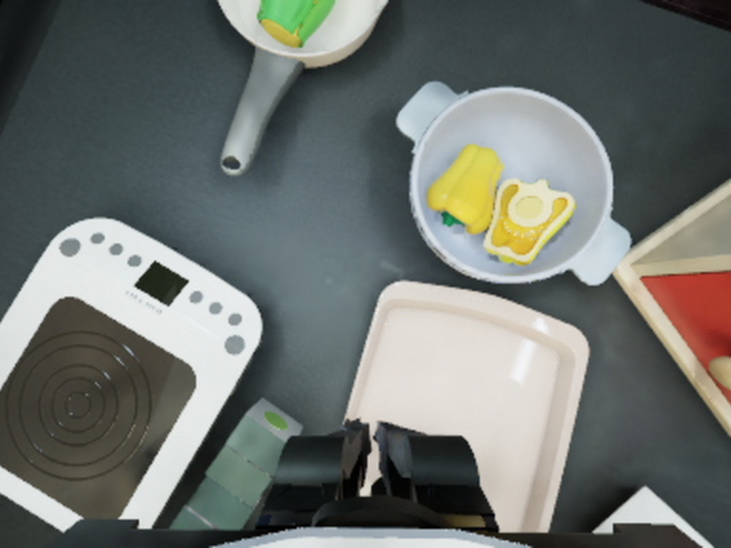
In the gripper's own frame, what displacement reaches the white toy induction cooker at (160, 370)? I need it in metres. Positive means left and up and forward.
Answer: [0.133, 0.021, 0.048]
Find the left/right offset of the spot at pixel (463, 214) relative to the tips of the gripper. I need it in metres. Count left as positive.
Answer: -0.060
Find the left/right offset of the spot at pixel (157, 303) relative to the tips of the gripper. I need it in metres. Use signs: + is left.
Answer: 0.137
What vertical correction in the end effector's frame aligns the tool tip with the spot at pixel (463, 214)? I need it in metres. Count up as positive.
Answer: 0.121
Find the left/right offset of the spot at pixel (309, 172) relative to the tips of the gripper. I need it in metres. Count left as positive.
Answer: 0.045
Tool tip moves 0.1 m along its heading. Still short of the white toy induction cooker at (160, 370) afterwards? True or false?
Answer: False.
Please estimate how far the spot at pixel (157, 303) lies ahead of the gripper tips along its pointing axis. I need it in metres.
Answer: 0.048
